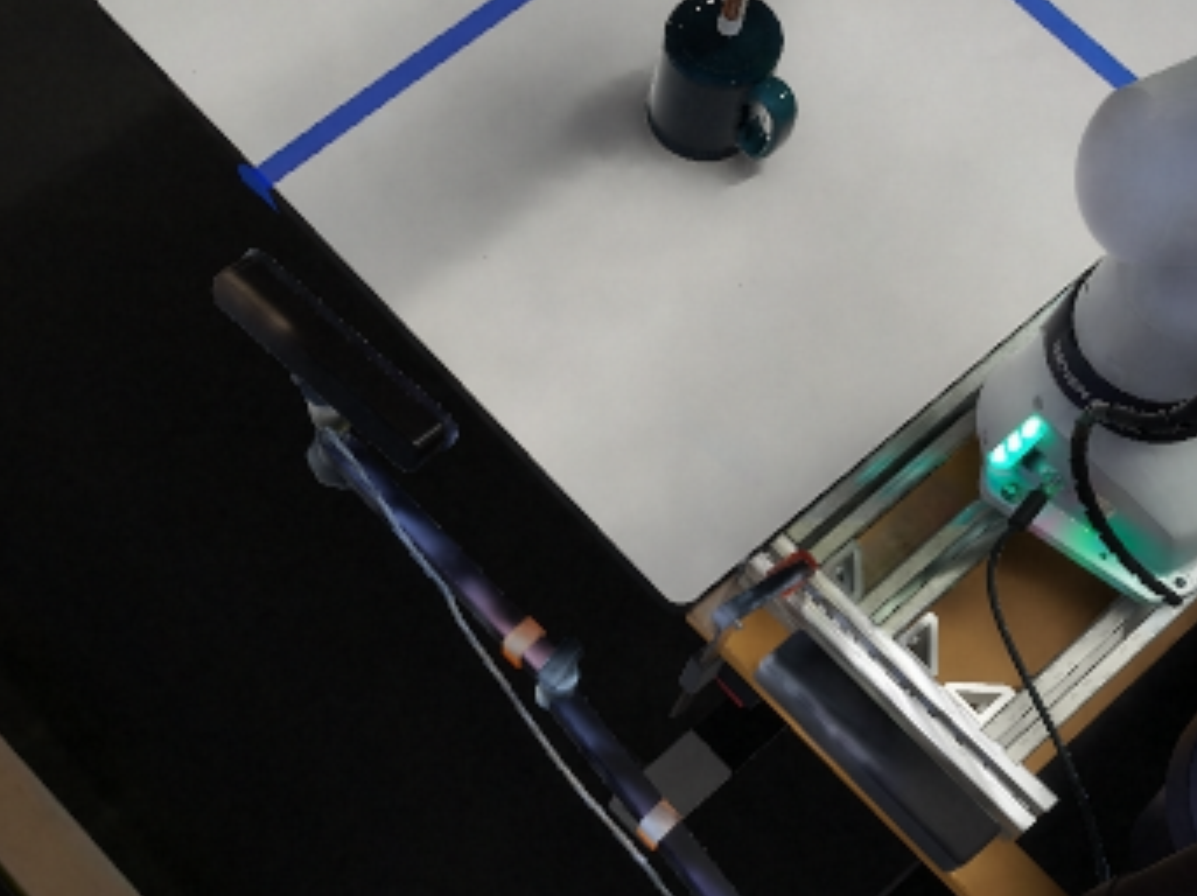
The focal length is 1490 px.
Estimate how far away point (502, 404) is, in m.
1.19
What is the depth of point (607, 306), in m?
1.21
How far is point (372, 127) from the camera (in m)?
1.26
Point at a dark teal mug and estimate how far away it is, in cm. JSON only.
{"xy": [701, 78], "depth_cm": 116.6}
